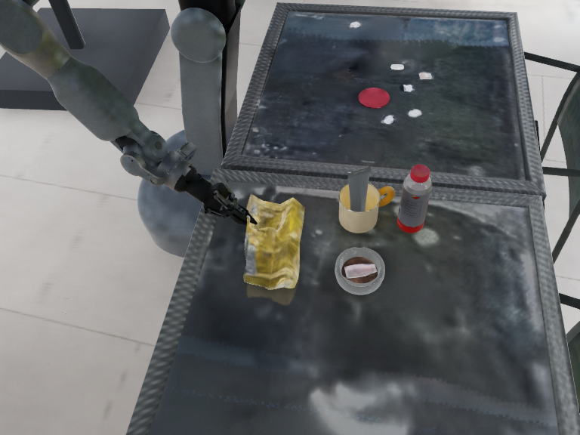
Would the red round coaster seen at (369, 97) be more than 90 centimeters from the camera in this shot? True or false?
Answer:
true
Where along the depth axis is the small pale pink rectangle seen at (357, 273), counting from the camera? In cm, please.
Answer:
112.4 centimeters
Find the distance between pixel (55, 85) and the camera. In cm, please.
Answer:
105.4 centimeters
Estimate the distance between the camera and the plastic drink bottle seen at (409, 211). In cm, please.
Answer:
113.9 centimeters
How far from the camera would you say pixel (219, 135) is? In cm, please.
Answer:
165.8 centimeters
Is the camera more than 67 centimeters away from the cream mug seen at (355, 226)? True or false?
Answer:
true
